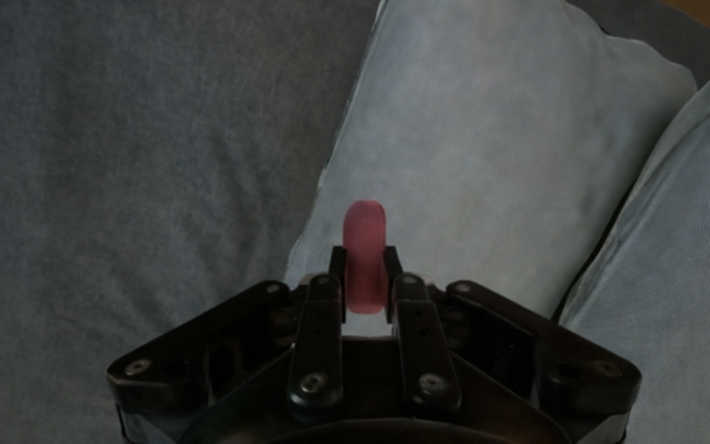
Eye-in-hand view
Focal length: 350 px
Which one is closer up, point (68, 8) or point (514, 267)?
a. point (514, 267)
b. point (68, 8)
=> a.
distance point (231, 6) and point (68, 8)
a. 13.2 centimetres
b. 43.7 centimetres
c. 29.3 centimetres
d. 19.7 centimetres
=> d.
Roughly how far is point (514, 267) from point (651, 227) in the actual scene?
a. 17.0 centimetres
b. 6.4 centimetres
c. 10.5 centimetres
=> c.
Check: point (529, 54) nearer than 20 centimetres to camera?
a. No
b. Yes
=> a.
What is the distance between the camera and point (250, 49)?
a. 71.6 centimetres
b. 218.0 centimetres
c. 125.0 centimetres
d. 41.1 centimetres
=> d.
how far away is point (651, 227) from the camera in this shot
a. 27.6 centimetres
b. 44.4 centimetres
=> a.
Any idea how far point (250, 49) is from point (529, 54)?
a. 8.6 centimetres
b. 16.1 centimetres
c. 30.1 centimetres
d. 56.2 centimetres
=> c.
